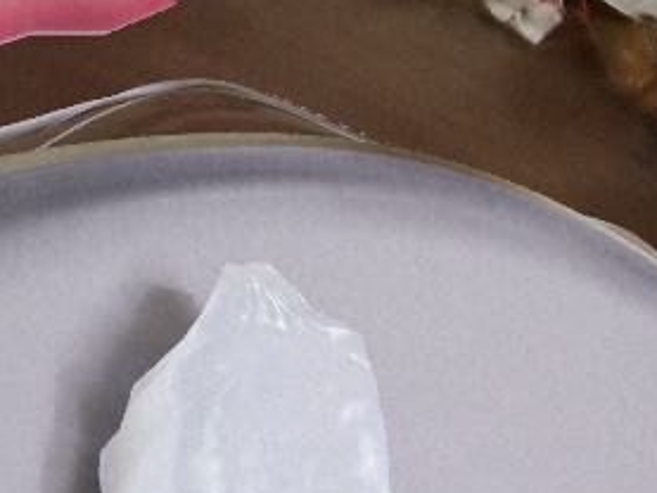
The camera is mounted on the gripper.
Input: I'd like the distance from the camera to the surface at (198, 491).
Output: 281 mm.
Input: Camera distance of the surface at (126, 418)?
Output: 310 mm.
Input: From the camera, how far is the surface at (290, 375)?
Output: 312 mm.
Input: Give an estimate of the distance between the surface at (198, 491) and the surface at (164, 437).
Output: 19 mm.
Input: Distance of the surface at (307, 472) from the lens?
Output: 302 mm.
